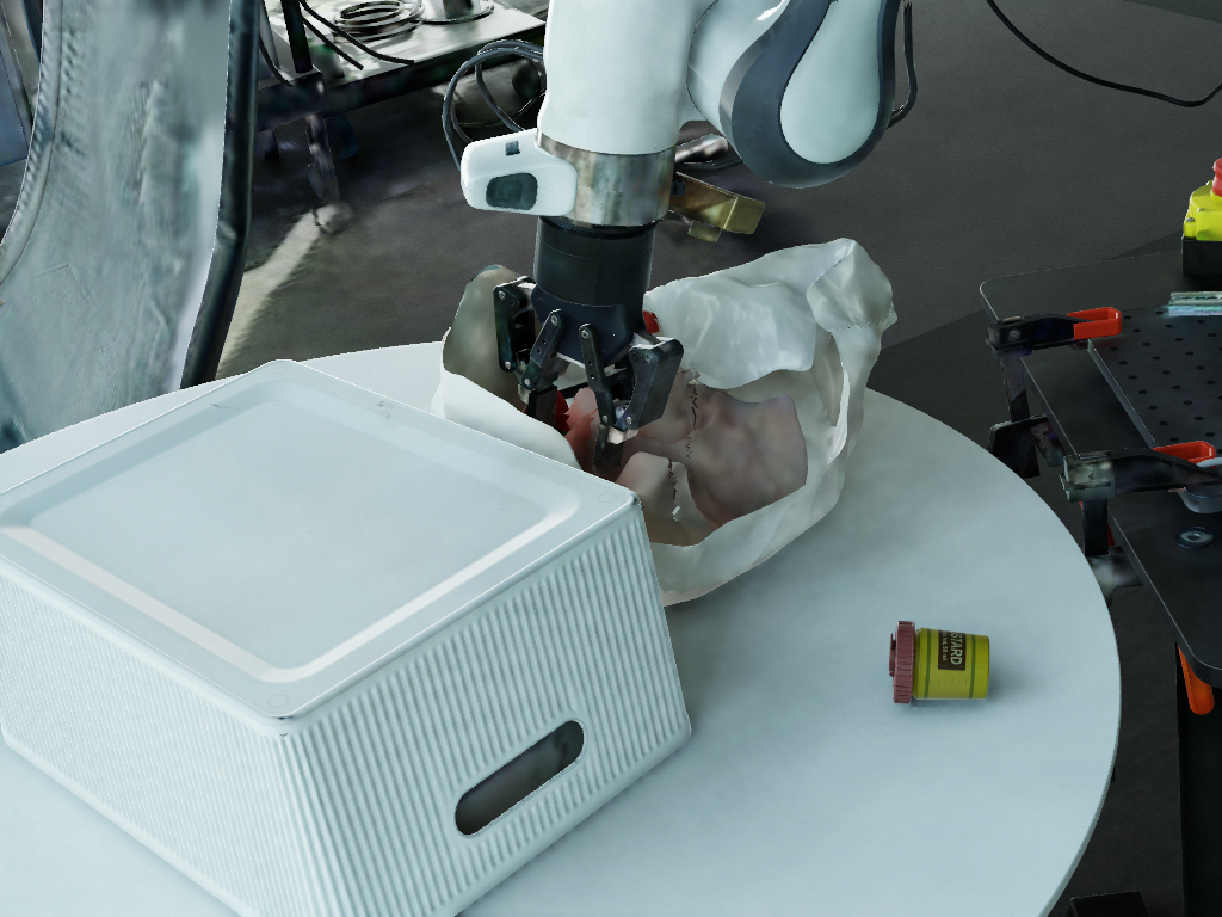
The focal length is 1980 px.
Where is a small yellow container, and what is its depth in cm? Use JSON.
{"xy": [915, 666], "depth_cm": 115.6}
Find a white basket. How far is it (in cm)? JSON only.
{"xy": [360, 682], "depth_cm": 99.3}
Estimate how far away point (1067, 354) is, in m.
1.551
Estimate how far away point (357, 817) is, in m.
1.007
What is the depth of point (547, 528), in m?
1.099
